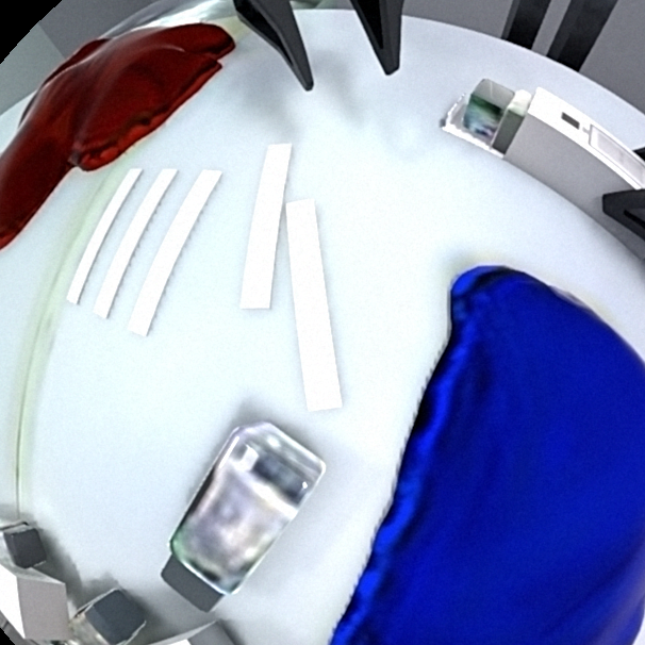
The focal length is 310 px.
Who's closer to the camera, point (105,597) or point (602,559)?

Point (602,559)

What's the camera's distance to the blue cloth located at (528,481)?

3.2 in

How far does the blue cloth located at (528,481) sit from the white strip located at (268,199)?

7.3 in

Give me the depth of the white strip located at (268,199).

6.7 in

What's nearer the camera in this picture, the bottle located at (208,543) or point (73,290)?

The bottle located at (208,543)

